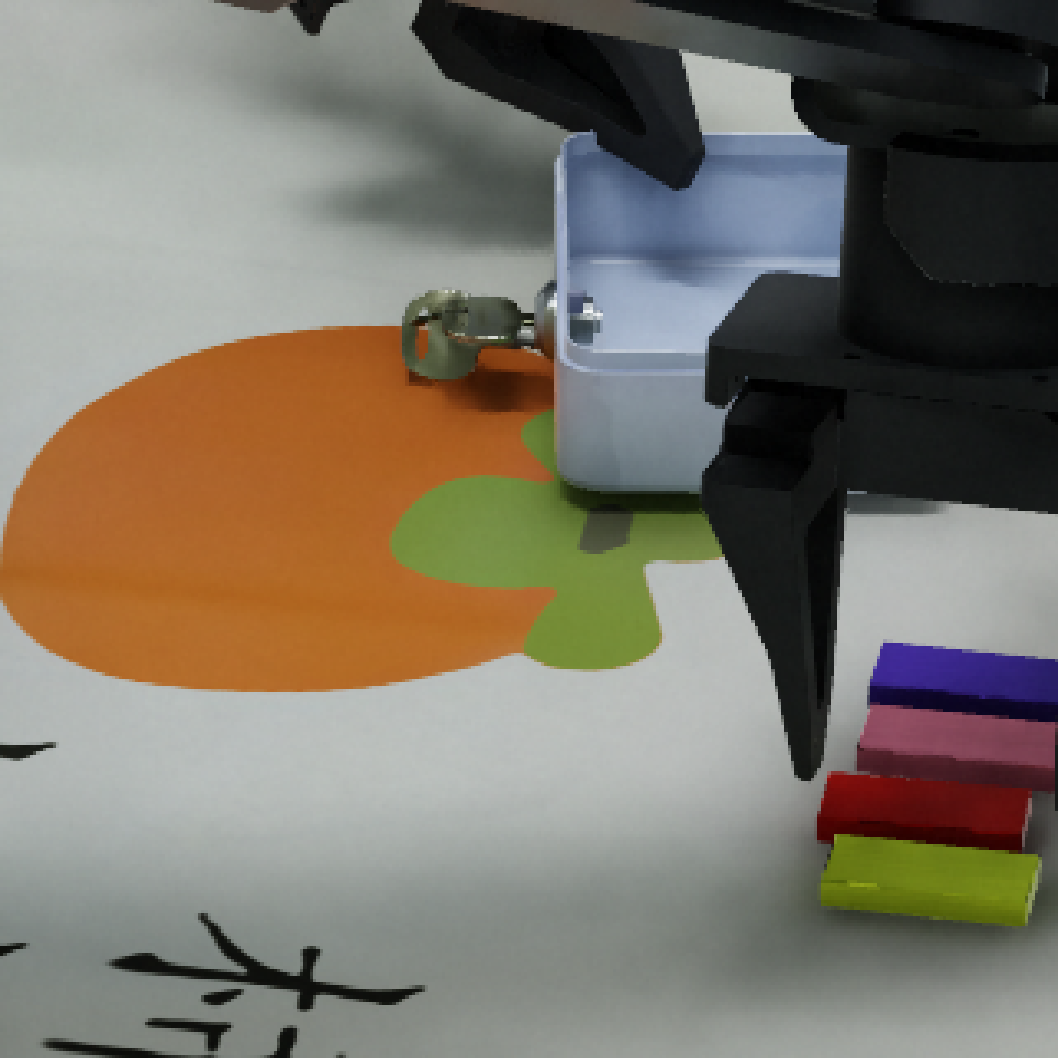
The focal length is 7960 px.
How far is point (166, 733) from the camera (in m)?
1.75
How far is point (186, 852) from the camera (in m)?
1.71
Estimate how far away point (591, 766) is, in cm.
175.0
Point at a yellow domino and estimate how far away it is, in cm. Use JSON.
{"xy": [901, 881], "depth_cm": 169.6}
